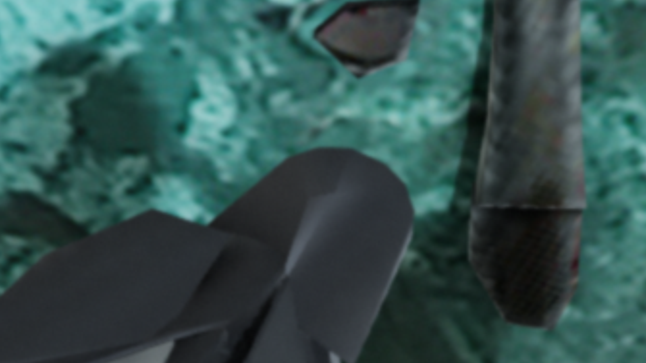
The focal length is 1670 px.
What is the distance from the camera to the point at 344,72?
0.157m

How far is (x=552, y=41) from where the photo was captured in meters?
0.149

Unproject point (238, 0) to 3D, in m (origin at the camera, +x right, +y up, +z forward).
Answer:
(-0.008, 0.016, 0.153)

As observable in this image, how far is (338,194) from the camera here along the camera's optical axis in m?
0.096

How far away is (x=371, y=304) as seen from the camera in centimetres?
10.1

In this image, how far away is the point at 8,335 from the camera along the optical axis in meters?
0.088

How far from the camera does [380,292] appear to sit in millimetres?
102

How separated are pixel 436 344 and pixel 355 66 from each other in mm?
36

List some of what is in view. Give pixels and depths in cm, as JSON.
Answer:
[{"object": "flat chocolate chip", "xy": [382, 39], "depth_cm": 15.1}]

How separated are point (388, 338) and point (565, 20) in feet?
0.143

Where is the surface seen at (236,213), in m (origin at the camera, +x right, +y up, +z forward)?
(-0.005, -0.002, 0.100)

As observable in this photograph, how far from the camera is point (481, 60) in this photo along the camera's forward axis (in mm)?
154

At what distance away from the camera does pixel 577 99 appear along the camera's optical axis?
151 mm
